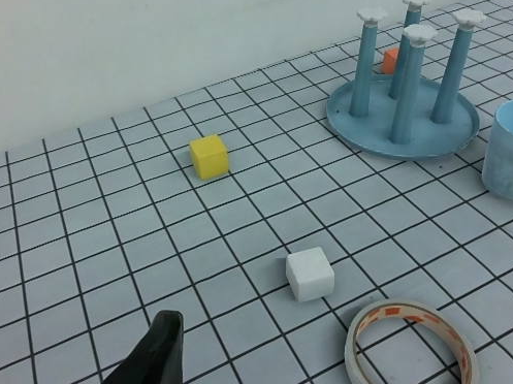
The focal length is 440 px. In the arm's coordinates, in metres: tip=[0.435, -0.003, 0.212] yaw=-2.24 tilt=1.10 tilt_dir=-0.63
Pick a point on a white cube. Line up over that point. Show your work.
White cube: pixel (305, 274)
Where the gripper would land: below the image
Offset right in the image ≈ 0.006 m
Offset up in the image ≈ 0.162 m
Image right, in the arm's axes = (cos(yaw), sin(yaw)) = (cos(-2.24), sin(-2.24)) = (-0.620, -0.784)
Image up, in the arm's axes = (-sin(yaw), cos(yaw)) = (0.784, -0.620)
Move = offset right × image right + offset up × image up = 0.006 × (-0.620, -0.784) + 0.162 × (0.784, -0.620) = (0.123, -0.105) m
Goal = tip + move = (0.435, -0.003) + (0.123, -0.105) = (0.558, -0.108) m
Distance to move = √(0.123² + (-0.105)²) = 0.162 m
Lined up to begin with (within 0.02 m)? 0.162 ≥ 0.02, so no
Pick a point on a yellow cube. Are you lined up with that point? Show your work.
Yellow cube: pixel (209, 151)
Where the gripper would land: below the image
Offset right in the image ≈ -0.079 m
Offset up in the image ≈ 0.325 m
Image right, in the arm's axes = (cos(yaw), sin(yaw)) = (cos(-2.24), sin(-2.24)) = (-0.620, -0.784)
Image up, in the arm's axes = (-sin(yaw), cos(yaw)) = (0.784, -0.620)
Move = offset right × image right + offset up × image up = -0.079 × (-0.620, -0.784) + 0.325 × (0.784, -0.620) = (0.304, -0.140) m
Goal = tip + move = (0.435, -0.003) + (0.304, -0.140) = (0.739, -0.143) m
Distance to move = √(0.304² + (-0.140)²) = 0.335 m
Lined up (within 0.02 m)? 0.335 ≥ 0.02, so no
